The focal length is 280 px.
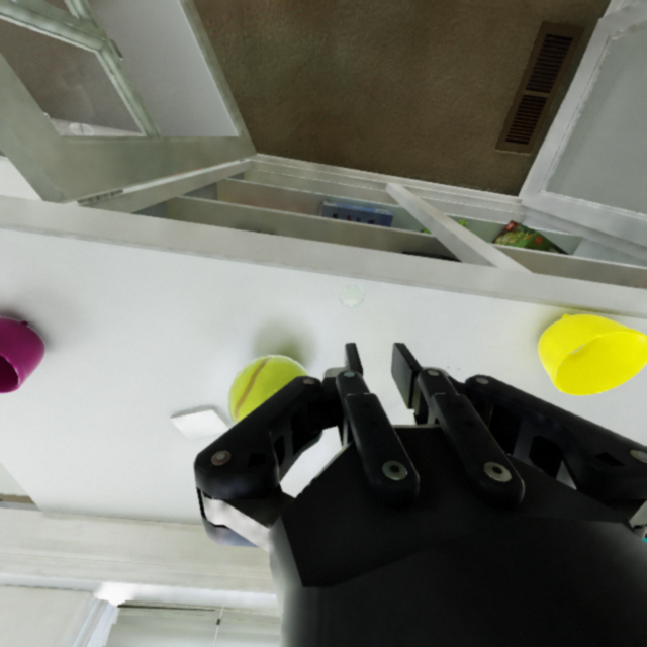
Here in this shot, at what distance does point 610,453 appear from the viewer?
0.263 feet

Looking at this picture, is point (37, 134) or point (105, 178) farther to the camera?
point (105, 178)

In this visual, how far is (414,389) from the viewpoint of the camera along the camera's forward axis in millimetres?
133

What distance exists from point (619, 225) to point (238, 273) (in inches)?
38.06

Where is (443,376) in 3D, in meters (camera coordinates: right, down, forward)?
(0.051, 0.023, 0.122)

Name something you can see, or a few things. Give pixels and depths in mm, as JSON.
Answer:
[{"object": "white rectangular tile", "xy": [201, 423], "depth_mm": 280}, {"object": "yellow cup", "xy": [602, 366], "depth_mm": 212}, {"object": "glass drop", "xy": [355, 293], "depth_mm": 195}]

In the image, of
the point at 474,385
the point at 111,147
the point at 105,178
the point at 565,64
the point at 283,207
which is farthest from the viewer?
the point at 565,64

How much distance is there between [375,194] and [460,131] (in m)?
0.382

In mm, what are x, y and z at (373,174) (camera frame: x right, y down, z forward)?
(186, -553, 1052)

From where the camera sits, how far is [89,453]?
0.323m

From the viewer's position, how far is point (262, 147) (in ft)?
3.532

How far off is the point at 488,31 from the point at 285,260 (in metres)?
1.246

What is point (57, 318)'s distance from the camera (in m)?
0.222

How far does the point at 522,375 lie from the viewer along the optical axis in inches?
9.62

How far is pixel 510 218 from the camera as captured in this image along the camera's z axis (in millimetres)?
1090

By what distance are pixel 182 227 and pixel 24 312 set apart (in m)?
0.138

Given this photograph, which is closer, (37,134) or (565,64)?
(37,134)

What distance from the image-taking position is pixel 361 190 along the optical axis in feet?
3.419
